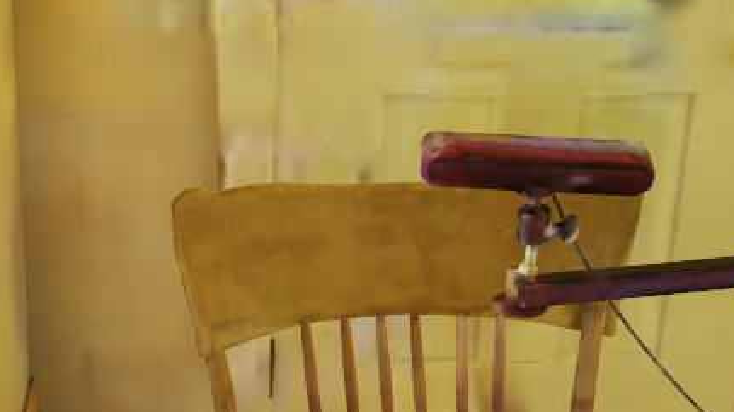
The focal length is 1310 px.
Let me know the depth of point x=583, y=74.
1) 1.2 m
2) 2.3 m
2) 2.3 m

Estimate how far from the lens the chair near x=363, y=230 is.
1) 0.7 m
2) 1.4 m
2) 1.4 m

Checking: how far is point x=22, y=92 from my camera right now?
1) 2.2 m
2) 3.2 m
1) 2.2 m

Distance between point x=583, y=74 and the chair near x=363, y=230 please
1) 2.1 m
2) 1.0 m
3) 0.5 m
2) 1.0 m

